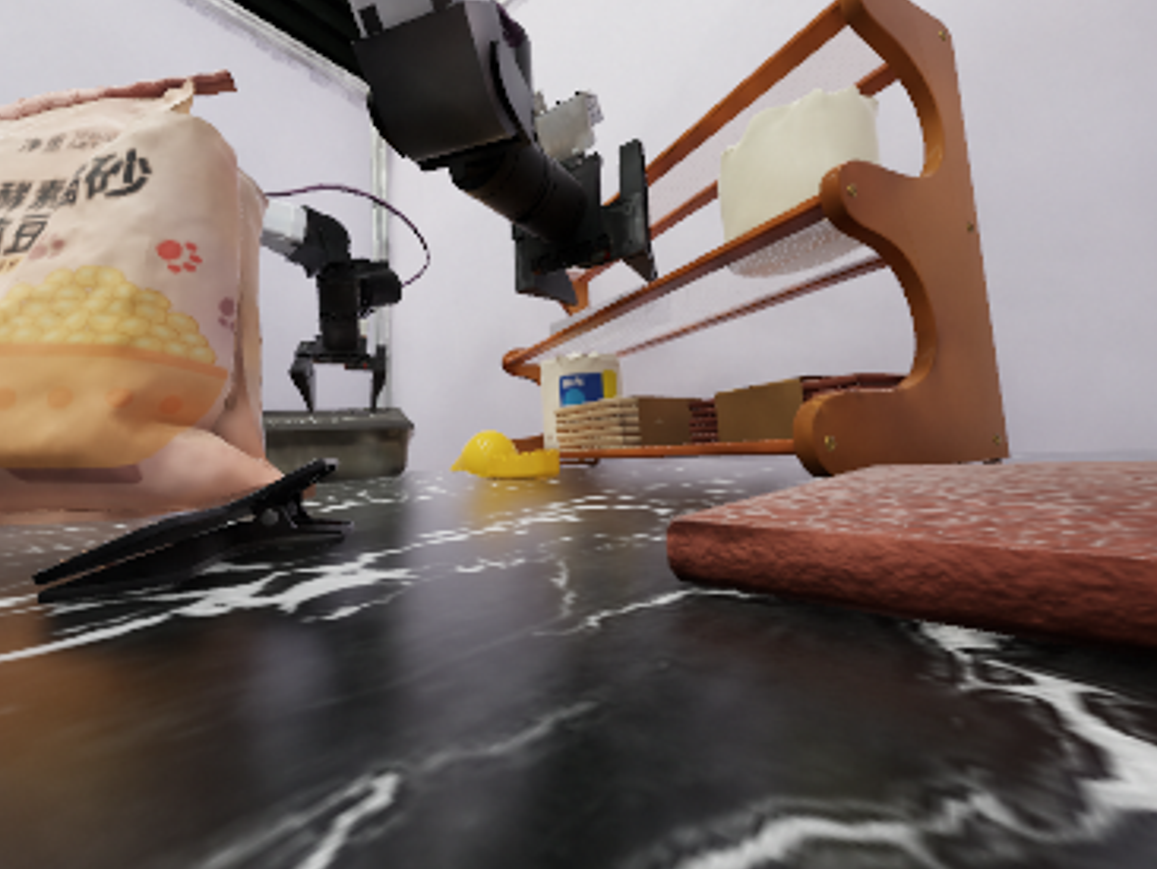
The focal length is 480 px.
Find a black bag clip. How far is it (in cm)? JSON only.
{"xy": [267, 510], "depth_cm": 12.6}
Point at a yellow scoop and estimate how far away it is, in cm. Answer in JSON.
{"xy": [491, 462], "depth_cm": 47.1}
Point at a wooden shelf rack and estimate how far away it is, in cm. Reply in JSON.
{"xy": [896, 36], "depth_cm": 29.9}
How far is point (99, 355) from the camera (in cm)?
22.4
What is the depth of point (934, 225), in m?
0.295
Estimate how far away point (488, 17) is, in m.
0.263
